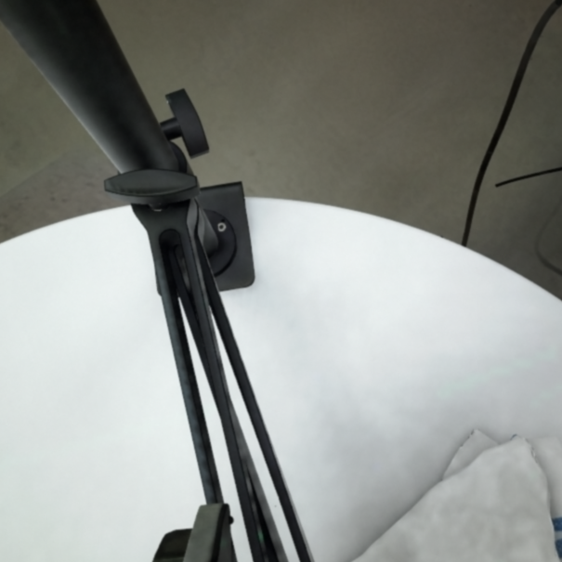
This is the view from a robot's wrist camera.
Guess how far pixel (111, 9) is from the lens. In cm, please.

133.5cm

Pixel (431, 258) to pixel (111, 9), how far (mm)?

1065mm

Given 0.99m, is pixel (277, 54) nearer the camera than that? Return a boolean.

false

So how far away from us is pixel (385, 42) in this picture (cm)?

131.0cm

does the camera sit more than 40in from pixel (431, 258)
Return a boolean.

false

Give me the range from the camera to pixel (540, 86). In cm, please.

128.9cm

